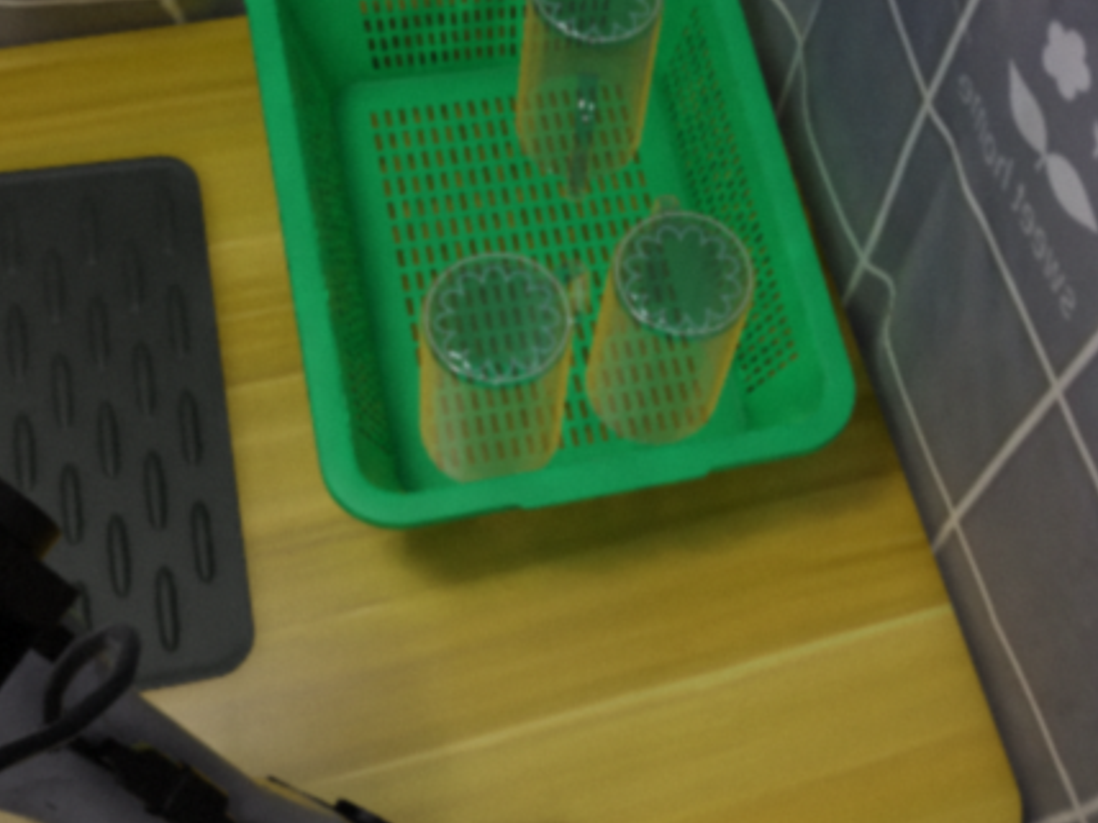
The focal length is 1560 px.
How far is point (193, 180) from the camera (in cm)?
88.0
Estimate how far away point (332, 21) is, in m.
0.89
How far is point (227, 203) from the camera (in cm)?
88.4
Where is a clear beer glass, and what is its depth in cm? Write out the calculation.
Position in the image: (581, 88)
Opposite edges: (521, 60), (651, 76)
Size in the image = sqrt((651 - 521)**2 + (76 - 60)**2) = 131 px
True size ~ 7.2 cm
Depth = focal length * true size / size in the image = 1560 * 7.2 / 131 = 85.7 cm
